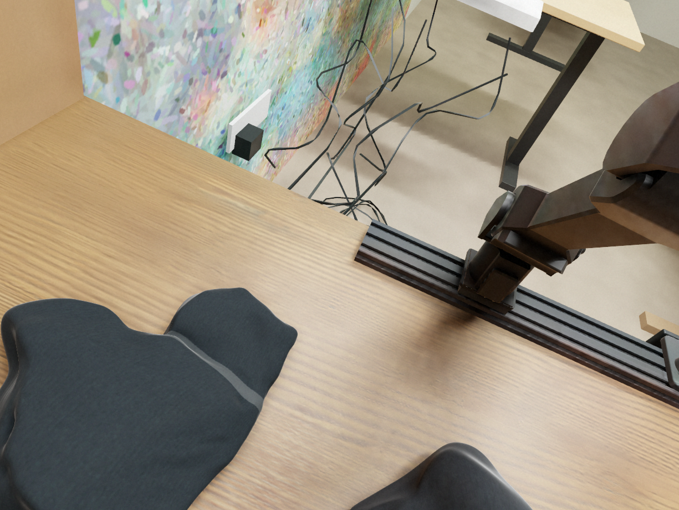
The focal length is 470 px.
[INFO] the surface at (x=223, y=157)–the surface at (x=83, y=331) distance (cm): 90.1
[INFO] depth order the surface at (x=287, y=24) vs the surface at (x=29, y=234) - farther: surface at (x=287, y=24)
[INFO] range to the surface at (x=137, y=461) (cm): 31.0
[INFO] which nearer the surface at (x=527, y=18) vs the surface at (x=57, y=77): surface at (x=57, y=77)
